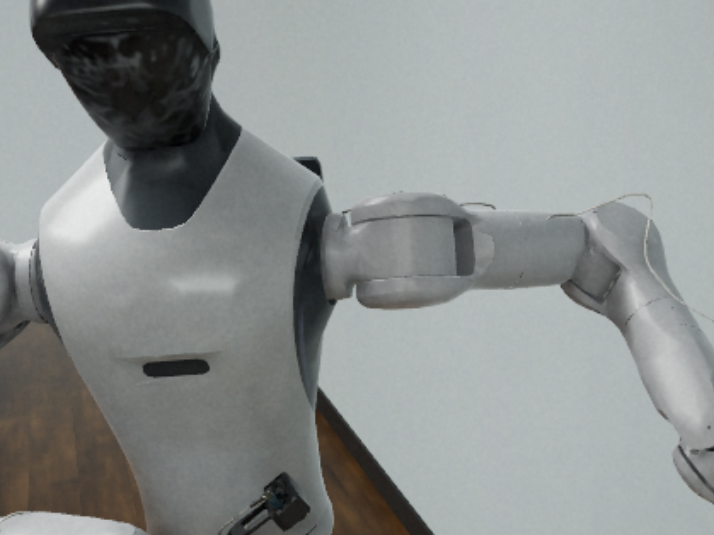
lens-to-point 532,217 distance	1.34 m.
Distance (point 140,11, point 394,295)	0.38 m.
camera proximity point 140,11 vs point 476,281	Point 140,11.
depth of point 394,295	1.23 m.
